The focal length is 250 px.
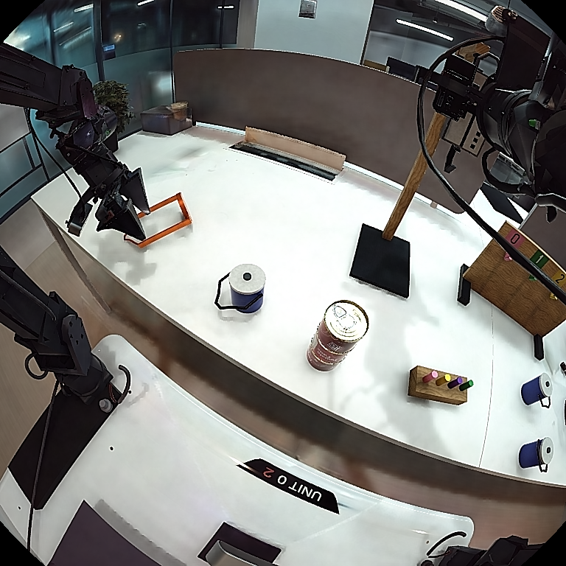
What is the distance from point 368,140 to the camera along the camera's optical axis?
25.80 inches

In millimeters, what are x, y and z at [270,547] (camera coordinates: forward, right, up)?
(186, -15, -315)

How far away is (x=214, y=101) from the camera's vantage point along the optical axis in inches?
30.61

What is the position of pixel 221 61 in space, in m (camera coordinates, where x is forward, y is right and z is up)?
(0.639, -0.216, 0.779)

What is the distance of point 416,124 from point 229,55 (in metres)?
0.651

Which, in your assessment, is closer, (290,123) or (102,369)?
(102,369)

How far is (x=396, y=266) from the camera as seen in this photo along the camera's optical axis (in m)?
0.487

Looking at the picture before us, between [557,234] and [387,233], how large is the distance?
0.653m

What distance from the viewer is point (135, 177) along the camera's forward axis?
0.348 metres

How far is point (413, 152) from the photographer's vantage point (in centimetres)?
60.7

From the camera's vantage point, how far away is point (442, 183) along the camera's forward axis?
103mm

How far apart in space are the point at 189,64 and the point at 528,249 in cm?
121.0

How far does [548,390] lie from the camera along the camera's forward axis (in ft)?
0.905

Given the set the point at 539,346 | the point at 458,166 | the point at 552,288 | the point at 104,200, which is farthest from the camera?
the point at 458,166

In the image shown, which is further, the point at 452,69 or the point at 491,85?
the point at 452,69

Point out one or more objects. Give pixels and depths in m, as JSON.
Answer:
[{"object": "gallows", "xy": [388, 268], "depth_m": 0.481}, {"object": "desk mat", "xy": [495, 197], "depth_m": 0.910}, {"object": "hatch cover", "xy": [267, 143], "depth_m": 0.790}, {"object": "dark red can", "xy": [329, 338], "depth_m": 0.279}, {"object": "orange holder", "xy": [172, 228], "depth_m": 0.454}, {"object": "dark box", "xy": [152, 121], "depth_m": 0.794}]

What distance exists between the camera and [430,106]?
0.486 meters

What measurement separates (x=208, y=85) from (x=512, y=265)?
3.612 feet
